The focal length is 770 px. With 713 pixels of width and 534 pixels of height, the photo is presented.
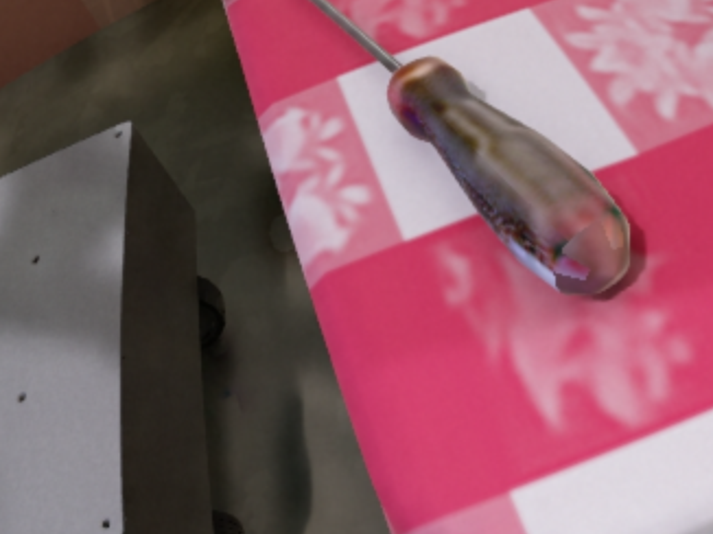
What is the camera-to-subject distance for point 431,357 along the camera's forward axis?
23.8 centimetres

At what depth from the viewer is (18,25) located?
6.001 ft

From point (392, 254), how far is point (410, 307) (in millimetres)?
23

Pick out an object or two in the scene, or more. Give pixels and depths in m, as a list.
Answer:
- brownish-grey handled screwdriver (508, 193): 0.226 m

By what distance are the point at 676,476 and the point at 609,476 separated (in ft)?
0.063

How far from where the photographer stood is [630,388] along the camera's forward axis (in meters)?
0.213

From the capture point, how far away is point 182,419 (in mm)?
852

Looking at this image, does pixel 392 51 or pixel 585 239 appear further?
pixel 392 51

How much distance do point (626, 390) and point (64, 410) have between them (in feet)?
2.152

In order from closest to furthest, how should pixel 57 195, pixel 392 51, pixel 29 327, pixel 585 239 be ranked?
pixel 585 239
pixel 392 51
pixel 29 327
pixel 57 195

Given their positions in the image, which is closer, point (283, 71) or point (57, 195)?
point (283, 71)

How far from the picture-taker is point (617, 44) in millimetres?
294

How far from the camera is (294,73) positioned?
0.339m

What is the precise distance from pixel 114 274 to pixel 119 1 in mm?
1325

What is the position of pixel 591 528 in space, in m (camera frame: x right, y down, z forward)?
(0.064, 0.070, 0.194)

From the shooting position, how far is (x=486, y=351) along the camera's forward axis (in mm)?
234

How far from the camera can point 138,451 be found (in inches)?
28.53

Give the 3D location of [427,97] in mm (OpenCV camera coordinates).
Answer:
(24, -60, 269)
